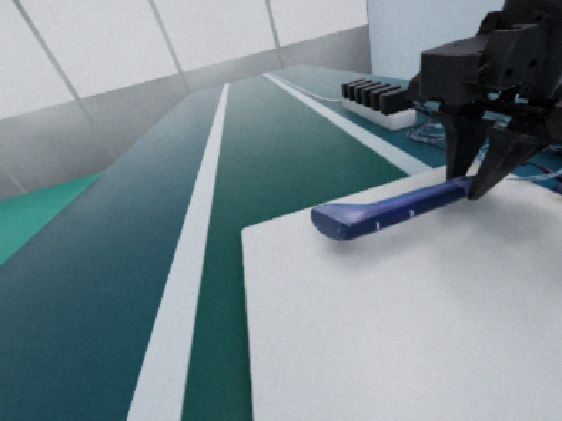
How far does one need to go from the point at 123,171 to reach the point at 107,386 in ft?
2.202

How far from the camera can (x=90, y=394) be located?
23.5cm

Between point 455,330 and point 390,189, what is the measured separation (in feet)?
0.649

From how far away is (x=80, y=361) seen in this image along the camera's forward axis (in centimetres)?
26.7

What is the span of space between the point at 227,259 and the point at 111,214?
33.4 centimetres

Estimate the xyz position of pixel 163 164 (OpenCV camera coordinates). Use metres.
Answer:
(-0.298, -0.118, 0.756)

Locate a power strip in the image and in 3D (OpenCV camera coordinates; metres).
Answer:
(387, 99), at (0.222, -0.222, 0.528)

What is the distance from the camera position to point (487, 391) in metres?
0.139

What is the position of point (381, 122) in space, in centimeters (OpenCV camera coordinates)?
(23.0, -19.2, 57.7)

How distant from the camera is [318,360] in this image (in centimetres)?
18.4

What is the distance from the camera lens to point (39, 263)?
1.506 feet

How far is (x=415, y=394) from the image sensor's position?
0.150m

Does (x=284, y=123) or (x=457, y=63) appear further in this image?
(x=284, y=123)

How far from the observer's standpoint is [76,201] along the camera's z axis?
673 millimetres

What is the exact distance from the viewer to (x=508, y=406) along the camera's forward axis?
131 millimetres

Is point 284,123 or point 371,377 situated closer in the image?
point 371,377

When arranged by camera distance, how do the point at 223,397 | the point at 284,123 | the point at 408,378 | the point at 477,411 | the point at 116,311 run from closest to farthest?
the point at 477,411, the point at 408,378, the point at 223,397, the point at 116,311, the point at 284,123

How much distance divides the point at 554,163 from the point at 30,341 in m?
0.639
